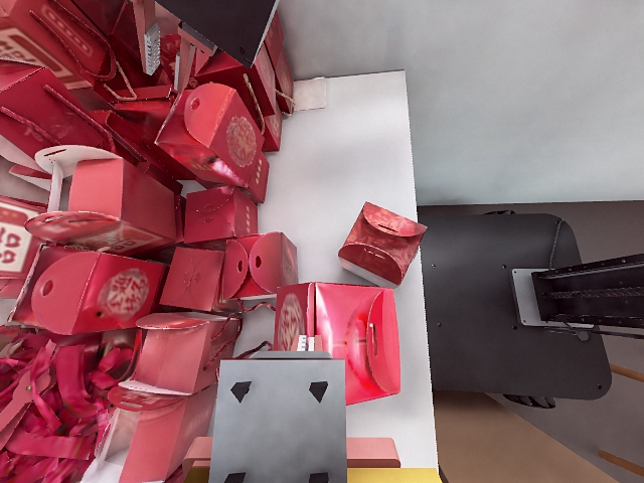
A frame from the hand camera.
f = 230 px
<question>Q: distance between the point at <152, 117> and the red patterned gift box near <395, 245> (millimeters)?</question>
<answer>438 millimeters</answer>
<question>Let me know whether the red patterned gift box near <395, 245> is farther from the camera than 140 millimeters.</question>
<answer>yes</answer>
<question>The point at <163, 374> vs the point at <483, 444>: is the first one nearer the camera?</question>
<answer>yes</answer>
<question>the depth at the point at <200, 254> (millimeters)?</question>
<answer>349 millimeters</answer>
